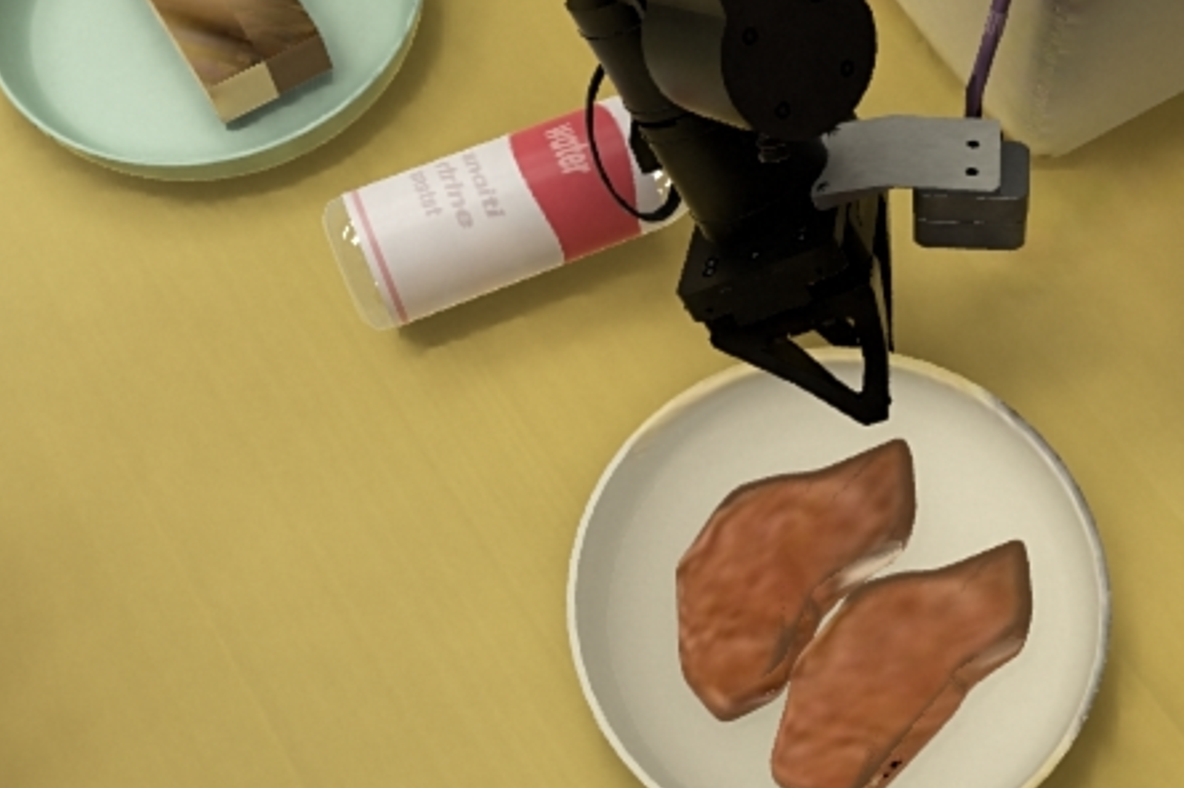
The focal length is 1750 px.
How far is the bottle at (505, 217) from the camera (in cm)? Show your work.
Physical span ≈ 5.8 cm
Opposite edges: (478, 146), (527, 276)
Span in the image = √((527 - 478)² + (276 - 146)²) = 139 px
Distance from the camera = focal length × physical span / span in the image = 1750 × 5.8 / 139 = 73.0 cm
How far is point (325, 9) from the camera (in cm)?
83.2
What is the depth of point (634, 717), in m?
0.675
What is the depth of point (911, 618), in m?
0.673
